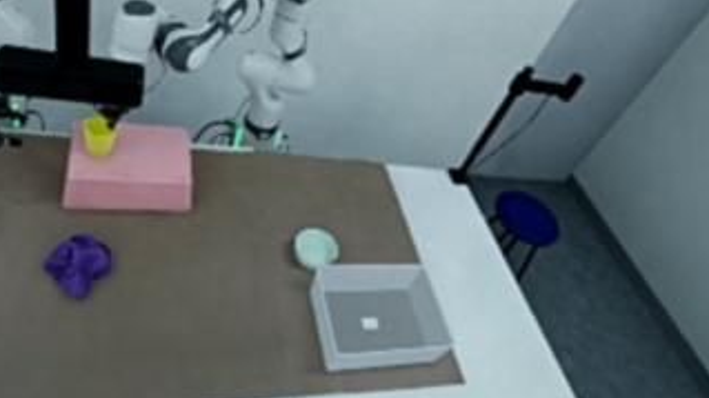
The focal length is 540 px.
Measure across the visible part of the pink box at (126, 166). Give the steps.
Physical size ≈ 24.1 cm
Opposite edges: (126, 208), (128, 124)
Size in pixels = √((128 - 126)² + (208 - 124)²) = 84 px
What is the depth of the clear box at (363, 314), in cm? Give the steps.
Physical size ≈ 33.7 cm
Opposite edges: (316, 319), (441, 307)
Size in pixels = √((441 - 316)² + (319 - 307)²) = 126 px
Distance = focal length × physical size / size in pixels = 540 × 33.7 / 126 = 144.4 cm
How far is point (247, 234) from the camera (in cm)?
149.6
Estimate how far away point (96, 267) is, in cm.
124.7
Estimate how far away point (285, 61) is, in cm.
167.3
